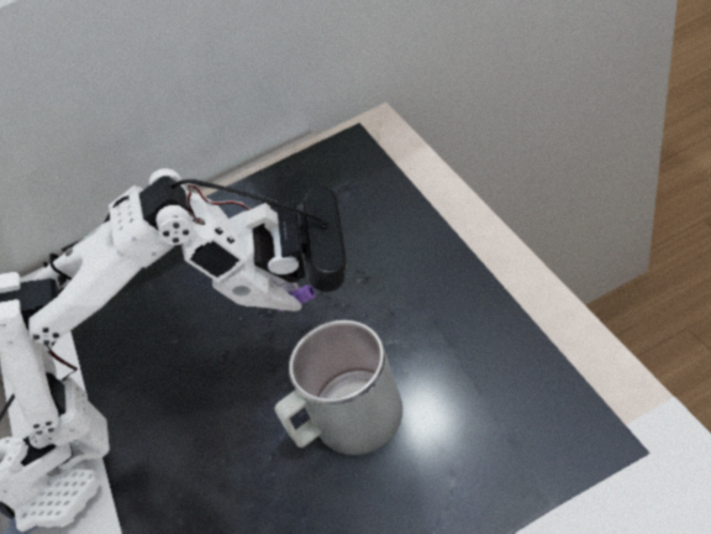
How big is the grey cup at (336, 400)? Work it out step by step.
True size ≈ 12.5 cm
Opposite edges: (312, 329), (355, 454)
Size in pixels = sqrt((355 - 312)^2 + (454 - 329)^2) = 132 px
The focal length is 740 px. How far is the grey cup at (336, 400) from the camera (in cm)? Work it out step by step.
Distance from the camera = focal length * true size / size in pixels = 740 * 12.5 / 132 = 70.1 cm
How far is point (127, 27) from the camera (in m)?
0.847
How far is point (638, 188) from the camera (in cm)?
146.4
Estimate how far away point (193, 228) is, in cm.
54.8
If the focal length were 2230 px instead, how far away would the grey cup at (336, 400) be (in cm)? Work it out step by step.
Distance from the camera = focal length * true size / size in pixels = 2230 * 12.5 / 132 = 211.2 cm
